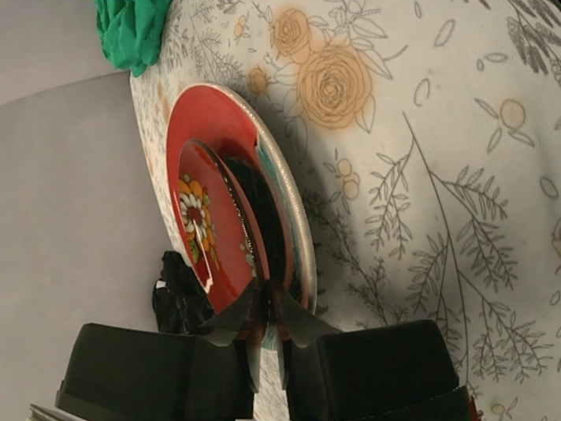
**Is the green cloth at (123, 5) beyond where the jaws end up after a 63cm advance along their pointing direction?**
No.

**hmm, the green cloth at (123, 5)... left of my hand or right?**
Left.

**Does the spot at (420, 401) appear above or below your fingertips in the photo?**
Below.

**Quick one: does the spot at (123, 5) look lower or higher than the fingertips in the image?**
Higher.

